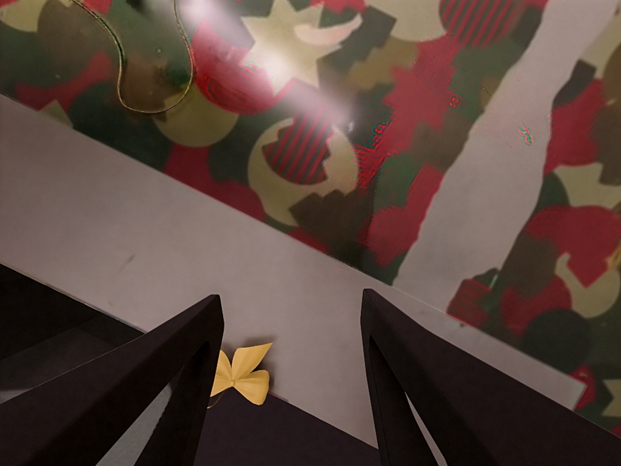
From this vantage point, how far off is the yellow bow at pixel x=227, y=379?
16.2 centimeters.
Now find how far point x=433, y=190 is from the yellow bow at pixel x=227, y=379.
14.6 centimeters.
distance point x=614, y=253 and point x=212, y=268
21.5 centimeters.
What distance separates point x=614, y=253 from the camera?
16.7 centimeters.
